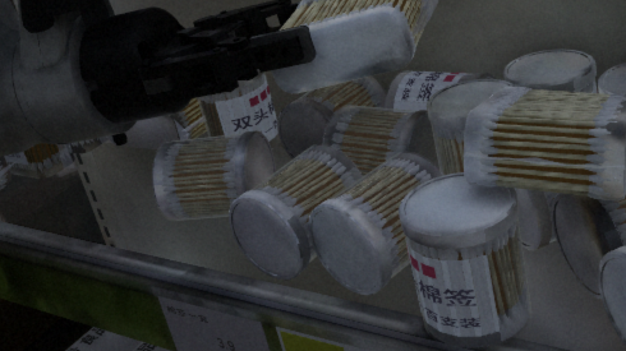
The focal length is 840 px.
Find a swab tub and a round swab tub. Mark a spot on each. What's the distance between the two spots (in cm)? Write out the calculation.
Swab tub: at (460, 305), depth ≈ 41.4 cm
Round swab tub: at (274, 221), depth ≈ 49.6 cm
Gap across the image ≈ 10.5 cm
Depth gap = 49.6 - 41.4 = 8.2 cm
Total distance = √(gap across the image² + depth gap²) = √(10.5² + 8.2²) = 13.3 cm
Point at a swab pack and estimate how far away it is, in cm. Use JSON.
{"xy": [362, 15], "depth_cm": 49.5}
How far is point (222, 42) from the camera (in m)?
0.520
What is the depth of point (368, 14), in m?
0.493
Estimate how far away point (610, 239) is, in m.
0.412
